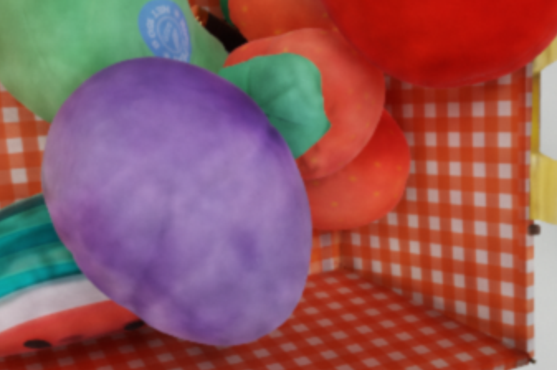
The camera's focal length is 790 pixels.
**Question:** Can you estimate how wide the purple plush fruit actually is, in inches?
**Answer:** 2.6

